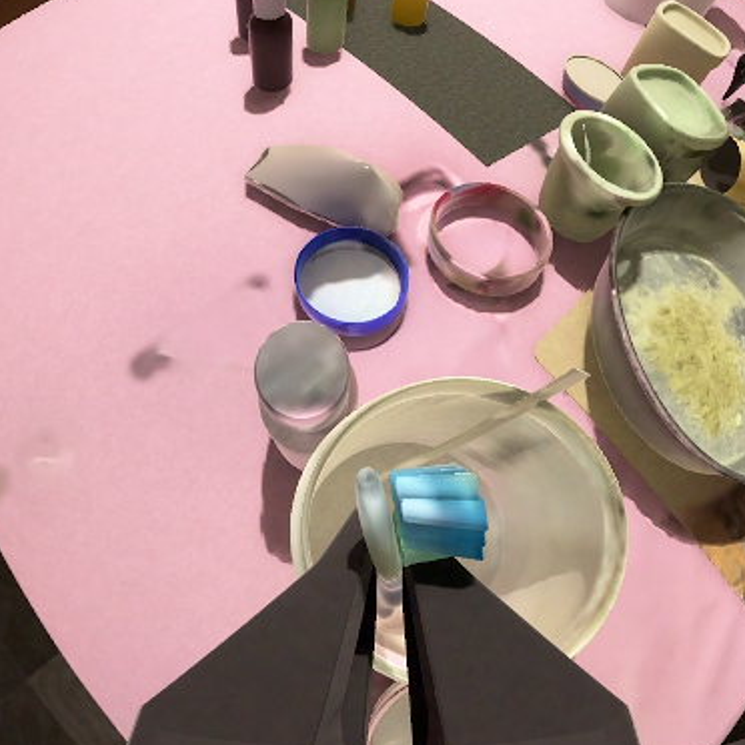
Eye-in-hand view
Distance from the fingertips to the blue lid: 23.2 centimeters.
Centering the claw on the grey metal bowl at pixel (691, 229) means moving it 25.4 centimeters to the right and 2.9 centimeters up.
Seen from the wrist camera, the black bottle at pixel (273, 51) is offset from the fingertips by 8.8 centimeters to the left.
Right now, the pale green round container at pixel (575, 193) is 28.9 centimeters from the gripper tips.
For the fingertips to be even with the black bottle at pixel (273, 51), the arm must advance 32.6 centimeters.
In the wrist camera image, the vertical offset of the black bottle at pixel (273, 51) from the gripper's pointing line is 15.2 centimeters up.
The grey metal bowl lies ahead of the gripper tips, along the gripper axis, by 29.5 centimeters.
